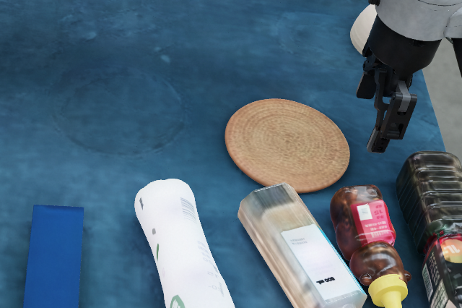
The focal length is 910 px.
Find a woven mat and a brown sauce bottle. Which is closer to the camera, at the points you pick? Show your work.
Woven mat: pixel (311, 146), depth ≈ 110.7 cm
Brown sauce bottle: pixel (360, 230), depth ≈ 98.1 cm
Depths: 98.1 < 110.7
Closer: brown sauce bottle
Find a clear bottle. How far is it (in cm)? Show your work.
Position in the image: (268, 217)
Opposite edges: (274, 276), (329, 240)
Size in the image = √((329 − 274)² + (276 − 240)²) = 66 px
Actual size ≈ 7.0 cm
Depth = focal length × actual size ÷ size in the image = 910 × 7.0 ÷ 66 = 96.5 cm
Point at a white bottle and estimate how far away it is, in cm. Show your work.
Position in the image: (172, 225)
Opposite edges: (159, 274), (212, 255)
Size in the image = √((212 − 159)² + (274 − 255)²) = 56 px
Actual size ≈ 5.6 cm
Depth = focal length × actual size ÷ size in the image = 910 × 5.6 ÷ 56 = 91.0 cm
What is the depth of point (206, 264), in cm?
90.1
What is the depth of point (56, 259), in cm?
90.7
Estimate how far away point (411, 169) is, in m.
1.045
